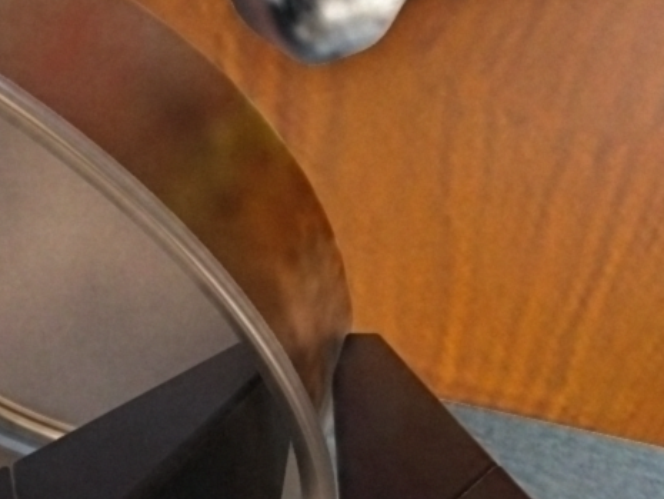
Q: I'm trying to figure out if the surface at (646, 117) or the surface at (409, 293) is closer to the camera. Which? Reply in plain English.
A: Of the surface at (646, 117) and the surface at (409, 293), the shallower in depth is the surface at (646, 117).
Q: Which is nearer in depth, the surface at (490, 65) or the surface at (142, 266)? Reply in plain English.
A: In the depth comparison of the surface at (490, 65) and the surface at (142, 266), the closer one is the surface at (142, 266).
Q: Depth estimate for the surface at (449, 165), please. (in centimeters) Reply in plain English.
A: The depth at the surface at (449, 165) is 17.6 centimetres.
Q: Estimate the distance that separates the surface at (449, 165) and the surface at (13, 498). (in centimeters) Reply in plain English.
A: The surface at (449, 165) and the surface at (13, 498) sit about 14.4 centimetres from each other.
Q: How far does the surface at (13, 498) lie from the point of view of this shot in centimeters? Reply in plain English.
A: The z-distance from the camera to the surface at (13, 498) is 4.6 centimetres.
